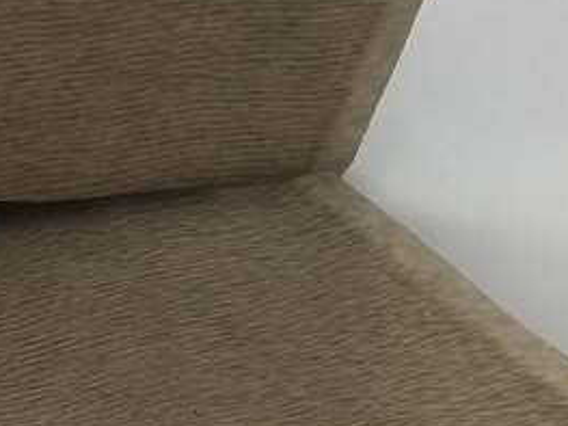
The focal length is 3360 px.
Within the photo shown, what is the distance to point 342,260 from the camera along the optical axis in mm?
673

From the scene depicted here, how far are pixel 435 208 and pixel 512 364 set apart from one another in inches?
3.21

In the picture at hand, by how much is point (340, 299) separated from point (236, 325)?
2.3 cm

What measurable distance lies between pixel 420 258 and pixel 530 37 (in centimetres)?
13.5

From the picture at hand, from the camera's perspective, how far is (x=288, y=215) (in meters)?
0.688

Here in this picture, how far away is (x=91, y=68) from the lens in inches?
25.55

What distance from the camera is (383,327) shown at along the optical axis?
2.137 feet

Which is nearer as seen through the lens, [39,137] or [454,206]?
[39,137]

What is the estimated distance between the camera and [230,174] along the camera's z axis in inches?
27.14

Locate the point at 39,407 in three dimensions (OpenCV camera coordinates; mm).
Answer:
(-45, 36, 624)

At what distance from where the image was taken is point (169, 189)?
68.7 centimetres

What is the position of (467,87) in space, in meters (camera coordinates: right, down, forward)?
(0.042, -0.029, 0.769)

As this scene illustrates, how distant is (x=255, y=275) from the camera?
0.666m

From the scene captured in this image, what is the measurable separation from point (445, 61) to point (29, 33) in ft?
0.555

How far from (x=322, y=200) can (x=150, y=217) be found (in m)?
0.037

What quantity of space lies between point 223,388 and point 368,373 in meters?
0.028

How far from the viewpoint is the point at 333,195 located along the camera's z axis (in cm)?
69.4

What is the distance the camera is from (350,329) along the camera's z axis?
2.132 feet

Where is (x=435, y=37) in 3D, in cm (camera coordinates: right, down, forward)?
(3.6, -4.1, 79.1)
